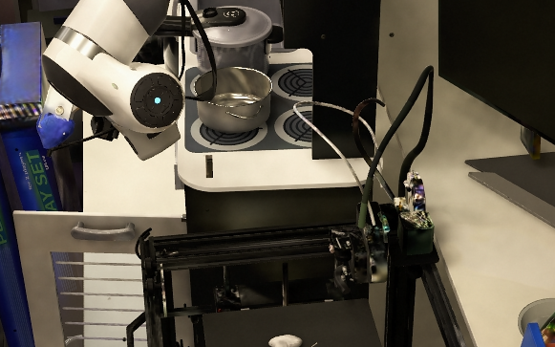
From the black open-frame printer at pixel column 229, row 331, how far is the silver metal pot at pixel column 234, row 89, in m? Digits only. -> 0.47
For this image, is the camera closer to the black open-frame printer at pixel column 229, row 331 or not, when compared with the grey cookware at pixel column 216, row 23? Yes or no? -> yes
What's the 3D distance the spot at pixel column 305, row 213 to the grey cookware at pixel column 216, row 23, in m? Digits only. -> 0.34
Which sits closer to the camera, the spot at pixel column 292, row 268 or the spot at pixel column 374, row 346, in this frame? -> spot at pixel column 374, row 346
Camera-to-spot at pixel column 390, row 271 range, in m? Digits only. -> 1.90
Can you tell me whether the silver metal pot at pixel column 234, row 89 or the spot at pixel column 26, row 108 is closer to the camera? -> silver metal pot at pixel column 234, row 89
Can you measure the spot at pixel column 318, row 70 to the spot at pixel column 26, row 108, in m? Digits only. -> 1.14
Has the spot at pixel column 335, row 177 got more than 1 meter of space between it and the camera? Yes or no? -> yes
